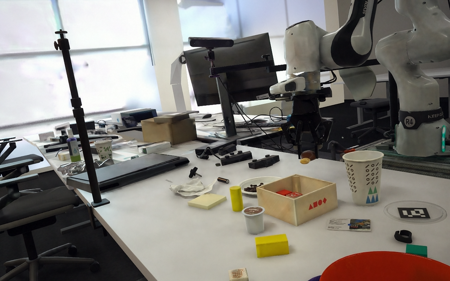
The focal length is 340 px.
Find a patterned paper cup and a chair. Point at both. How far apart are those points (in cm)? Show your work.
Patterned paper cup: pixel (360, 174), depth: about 77.0 cm
Chair: pixel (55, 201), depth: about 205.7 cm
Gap in the image plane: about 135.8 cm
Depth gap = 205.7 - 77.0 = 128.7 cm
Straight-line distance = sqrt(gap in the image plane^2 + depth gap^2) = sqrt(135.8^2 + 128.7^2) = 187.1 cm
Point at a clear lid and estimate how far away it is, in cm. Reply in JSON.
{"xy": [436, 212], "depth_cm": 71.0}
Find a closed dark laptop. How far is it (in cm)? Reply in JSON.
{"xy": [136, 167], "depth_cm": 136.2}
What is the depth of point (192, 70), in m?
2.052
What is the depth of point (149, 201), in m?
1.028
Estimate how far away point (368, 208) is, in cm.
77.7
